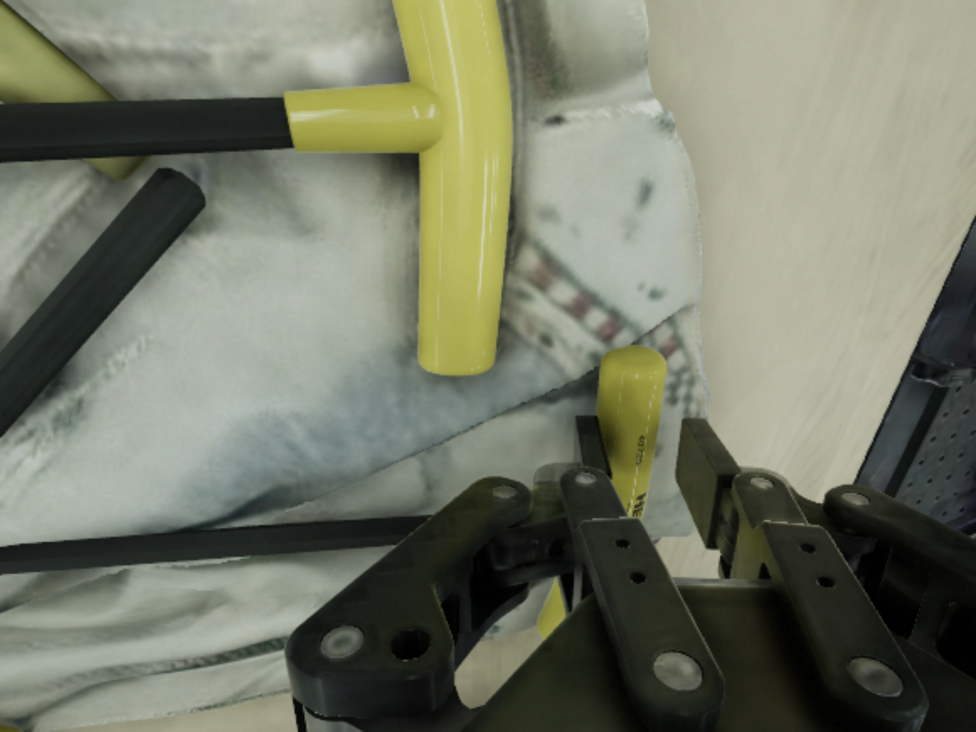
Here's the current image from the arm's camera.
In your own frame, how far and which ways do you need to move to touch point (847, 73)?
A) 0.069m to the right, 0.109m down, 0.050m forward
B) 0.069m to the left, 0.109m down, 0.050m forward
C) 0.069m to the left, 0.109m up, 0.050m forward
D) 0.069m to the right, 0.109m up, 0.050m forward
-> D
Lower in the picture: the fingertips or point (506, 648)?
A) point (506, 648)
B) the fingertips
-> A
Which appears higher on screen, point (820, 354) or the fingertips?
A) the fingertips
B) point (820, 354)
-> B
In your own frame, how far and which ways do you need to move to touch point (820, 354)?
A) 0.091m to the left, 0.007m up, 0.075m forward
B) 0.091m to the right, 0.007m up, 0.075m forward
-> B
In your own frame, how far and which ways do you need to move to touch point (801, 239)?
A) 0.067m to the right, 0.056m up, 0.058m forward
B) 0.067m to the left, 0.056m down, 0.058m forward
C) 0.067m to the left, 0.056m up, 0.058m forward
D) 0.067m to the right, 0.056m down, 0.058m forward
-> A
